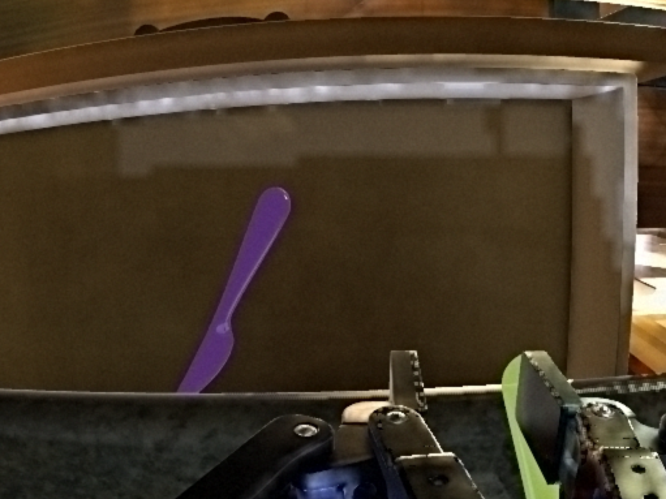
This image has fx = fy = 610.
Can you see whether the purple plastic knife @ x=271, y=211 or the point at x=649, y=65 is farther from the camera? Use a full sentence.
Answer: Of the purple plastic knife @ x=271, y=211 and the point at x=649, y=65, the one farther from the camera is the purple plastic knife @ x=271, y=211.
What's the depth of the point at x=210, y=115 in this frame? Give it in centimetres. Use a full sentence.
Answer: In camera coordinates, the point at x=210, y=115 has a depth of 39.1cm.
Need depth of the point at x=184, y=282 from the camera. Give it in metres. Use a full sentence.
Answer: The z-distance from the camera to the point at x=184, y=282 is 0.410m.
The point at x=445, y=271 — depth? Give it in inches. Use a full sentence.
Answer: Along the camera's viewing axis, the point at x=445, y=271 is 15.6in out.
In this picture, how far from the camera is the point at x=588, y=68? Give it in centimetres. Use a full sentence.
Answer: The point at x=588, y=68 has a depth from the camera of 29.3cm.
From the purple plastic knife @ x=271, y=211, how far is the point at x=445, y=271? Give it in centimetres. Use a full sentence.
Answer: The straight-line distance between the purple plastic knife @ x=271, y=211 and the point at x=445, y=271 is 12.0cm.
